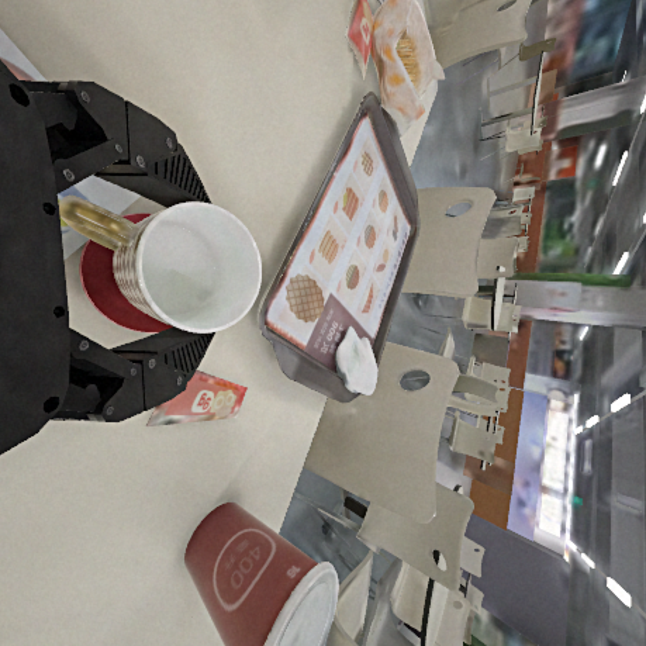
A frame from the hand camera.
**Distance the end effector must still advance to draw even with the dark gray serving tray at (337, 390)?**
Around 171 millimeters forward.

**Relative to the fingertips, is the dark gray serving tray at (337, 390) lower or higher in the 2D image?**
In the 2D image, the dark gray serving tray at (337, 390) appears lower than the fingertips.

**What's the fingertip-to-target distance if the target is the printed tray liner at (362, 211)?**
Close to 298 millimeters.

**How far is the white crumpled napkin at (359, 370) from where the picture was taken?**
The depth is 399 millimeters.

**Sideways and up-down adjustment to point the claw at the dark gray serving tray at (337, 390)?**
Move 106 millimeters to the right and 169 millimeters down to align with the dark gray serving tray at (337, 390).

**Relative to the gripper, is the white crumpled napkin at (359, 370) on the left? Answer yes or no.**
no

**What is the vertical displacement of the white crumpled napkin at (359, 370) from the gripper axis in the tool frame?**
Move 146 millimeters down.

